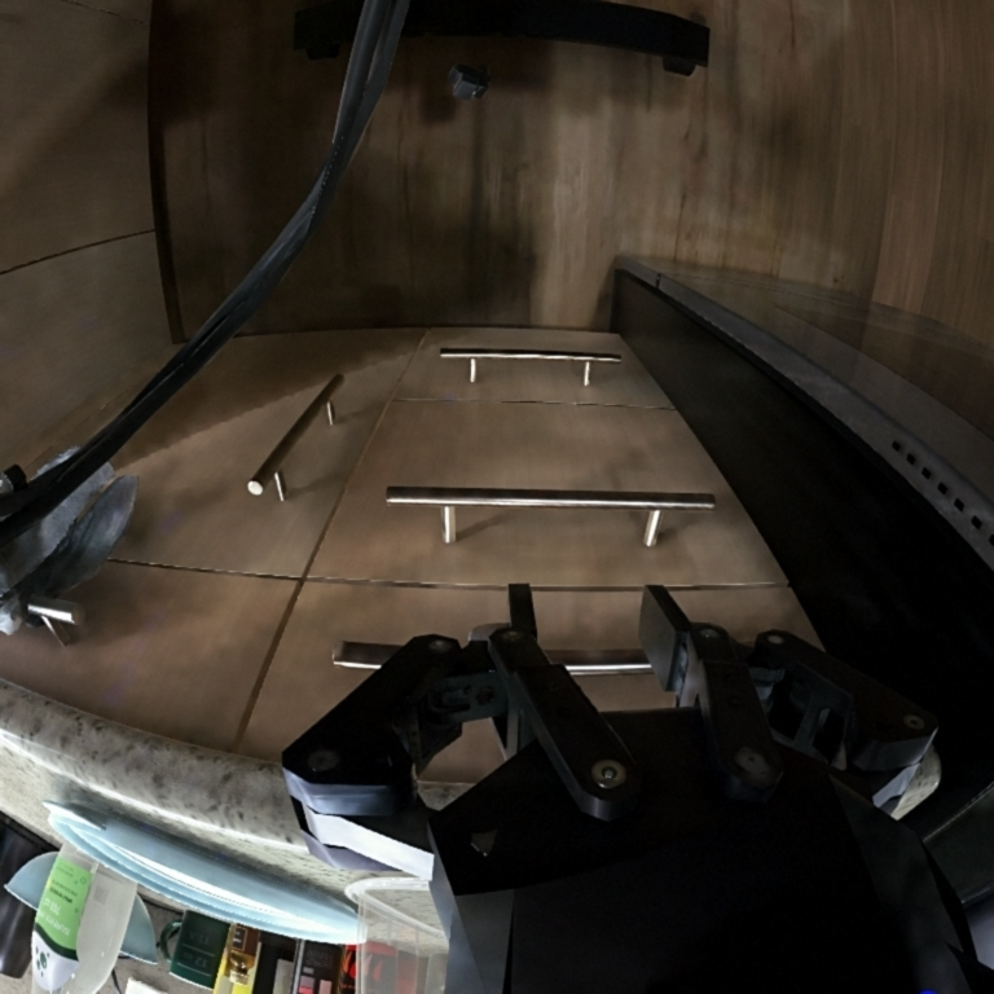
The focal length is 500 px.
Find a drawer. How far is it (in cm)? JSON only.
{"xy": [586, 373], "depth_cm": 55.6}
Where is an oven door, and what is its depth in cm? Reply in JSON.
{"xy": [888, 379], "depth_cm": 25.8}
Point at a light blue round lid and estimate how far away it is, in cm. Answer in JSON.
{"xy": [202, 870], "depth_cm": 13.7}
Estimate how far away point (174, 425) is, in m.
0.472
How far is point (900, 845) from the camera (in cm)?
3.7
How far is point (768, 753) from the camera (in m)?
0.071
